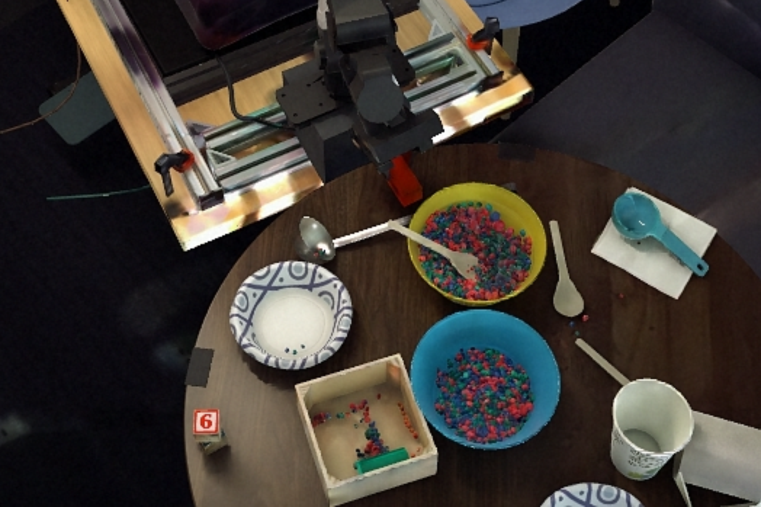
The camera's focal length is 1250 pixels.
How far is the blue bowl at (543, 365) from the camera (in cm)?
145.8
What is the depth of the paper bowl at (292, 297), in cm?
155.7
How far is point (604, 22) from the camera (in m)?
3.264
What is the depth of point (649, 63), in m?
2.688
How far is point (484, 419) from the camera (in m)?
1.499
